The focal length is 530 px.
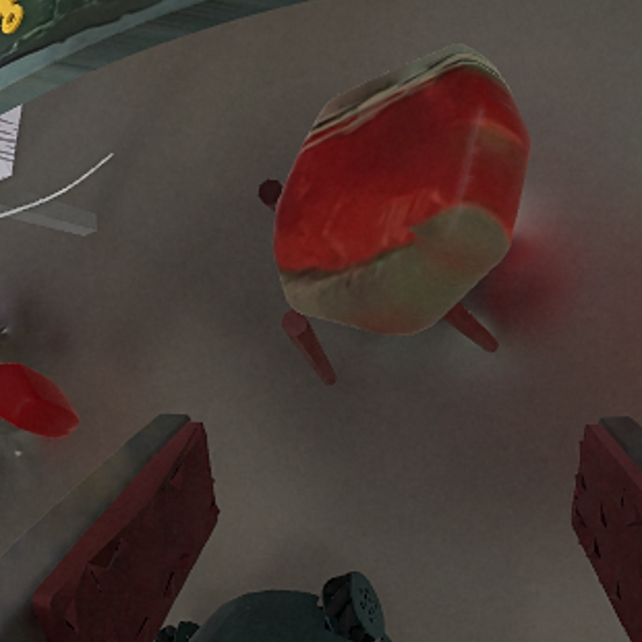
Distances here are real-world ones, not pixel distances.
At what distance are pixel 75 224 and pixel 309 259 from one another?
0.80 metres

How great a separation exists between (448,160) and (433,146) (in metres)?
0.02

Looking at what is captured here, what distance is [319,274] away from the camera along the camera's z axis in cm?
41.6

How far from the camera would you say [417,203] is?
0.35 metres

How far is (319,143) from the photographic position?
17.10 inches

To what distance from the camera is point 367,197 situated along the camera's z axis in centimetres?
38.9

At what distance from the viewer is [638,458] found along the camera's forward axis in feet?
0.17

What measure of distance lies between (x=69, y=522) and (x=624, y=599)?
5.9 centimetres

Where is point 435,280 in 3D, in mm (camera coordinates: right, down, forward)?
(76, -27, 344)

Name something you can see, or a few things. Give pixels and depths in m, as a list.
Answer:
- red stool [431, 214]: 0.334 m

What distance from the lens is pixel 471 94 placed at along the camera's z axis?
31.3cm

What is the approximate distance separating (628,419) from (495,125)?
295 mm

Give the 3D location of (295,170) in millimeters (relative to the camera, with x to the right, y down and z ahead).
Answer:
(-25, -133, 454)

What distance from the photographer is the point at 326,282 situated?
409 mm

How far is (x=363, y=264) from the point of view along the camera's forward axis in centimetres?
38.1
